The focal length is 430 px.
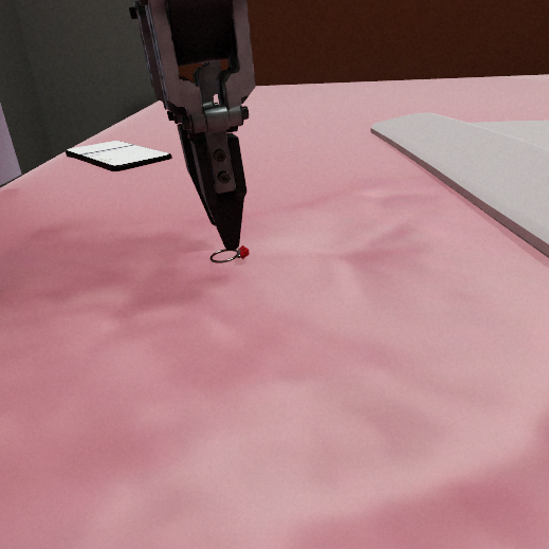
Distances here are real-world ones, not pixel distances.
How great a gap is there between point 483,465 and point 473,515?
0.02m

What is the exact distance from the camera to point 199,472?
0.420ft

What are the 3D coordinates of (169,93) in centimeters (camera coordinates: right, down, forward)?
(-4.1, -7.1, 16.9)

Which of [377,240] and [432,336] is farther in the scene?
[377,240]

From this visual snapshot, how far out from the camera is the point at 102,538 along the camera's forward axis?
110mm

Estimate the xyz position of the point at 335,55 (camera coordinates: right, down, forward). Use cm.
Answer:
(20.8, -74.7, 149.7)

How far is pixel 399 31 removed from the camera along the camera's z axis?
1.48 m

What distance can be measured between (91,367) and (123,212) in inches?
7.32

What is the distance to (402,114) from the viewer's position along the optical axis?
729mm

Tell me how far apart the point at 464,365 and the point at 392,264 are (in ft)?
0.28

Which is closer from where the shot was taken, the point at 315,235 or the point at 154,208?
the point at 315,235

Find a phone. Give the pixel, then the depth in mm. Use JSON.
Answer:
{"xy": [136, 157], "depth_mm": 468}

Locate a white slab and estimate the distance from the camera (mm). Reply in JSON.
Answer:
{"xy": [506, 171], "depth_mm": 331}

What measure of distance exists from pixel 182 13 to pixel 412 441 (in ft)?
0.55

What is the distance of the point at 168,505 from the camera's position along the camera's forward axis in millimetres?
118

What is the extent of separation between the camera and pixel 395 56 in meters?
1.51

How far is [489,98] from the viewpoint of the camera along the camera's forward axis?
2.918 feet

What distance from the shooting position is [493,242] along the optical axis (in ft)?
0.88

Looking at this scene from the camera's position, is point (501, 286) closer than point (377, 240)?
Yes
